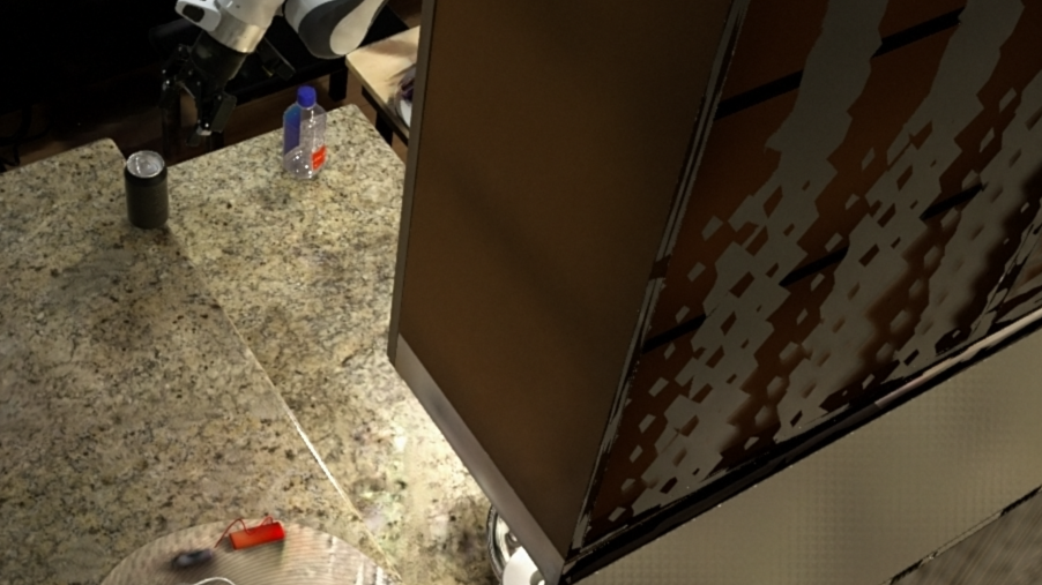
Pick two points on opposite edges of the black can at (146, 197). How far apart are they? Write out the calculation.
Real size: about 12.6 cm
Edges: (144, 151), (148, 229)
Size in the image = sqrt((148 - 144)^2 + (229 - 151)^2) = 78 px
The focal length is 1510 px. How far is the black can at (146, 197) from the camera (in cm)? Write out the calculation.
Depth = focal length * real size / size in the image = 1510 * 12.6 / 78 = 243.9 cm
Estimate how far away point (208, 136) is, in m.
3.45
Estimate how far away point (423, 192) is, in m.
1.42
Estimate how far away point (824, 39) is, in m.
1.04
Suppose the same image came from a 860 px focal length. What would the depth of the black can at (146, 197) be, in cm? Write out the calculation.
Depth = focal length * real size / size in the image = 860 * 12.6 / 78 = 138.9 cm
